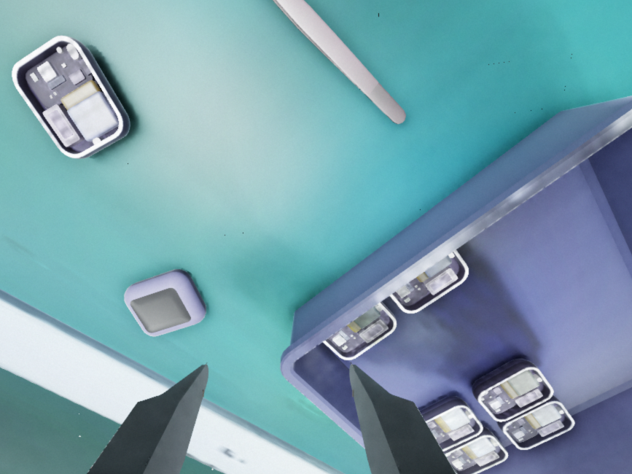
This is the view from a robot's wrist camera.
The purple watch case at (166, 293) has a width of 43 millimeters.
